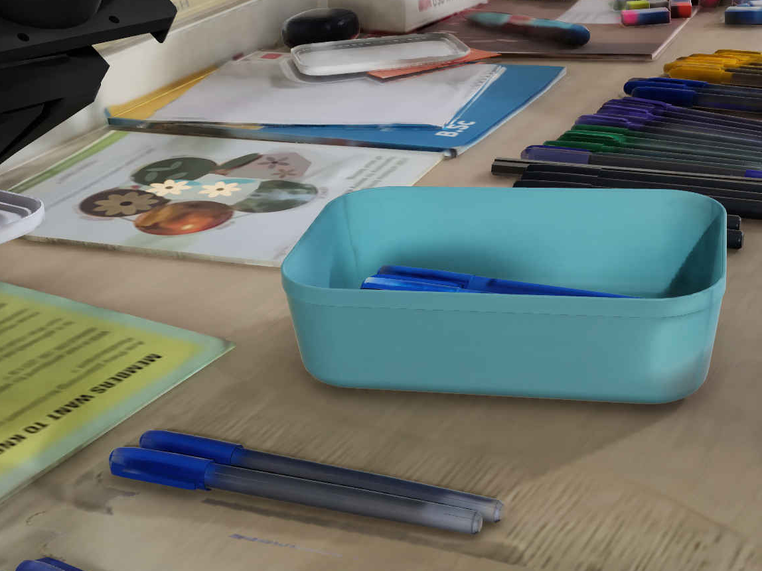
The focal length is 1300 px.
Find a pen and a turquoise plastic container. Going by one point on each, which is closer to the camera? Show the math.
Pen: pixel (350, 499), depth ≈ 44.6 cm
Turquoise plastic container: pixel (599, 239), depth ≈ 58.5 cm
Comparison: 44.6 < 58.5
Answer: pen
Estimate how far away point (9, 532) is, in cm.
45.9
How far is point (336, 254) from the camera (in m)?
0.596
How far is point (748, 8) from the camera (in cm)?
103.4
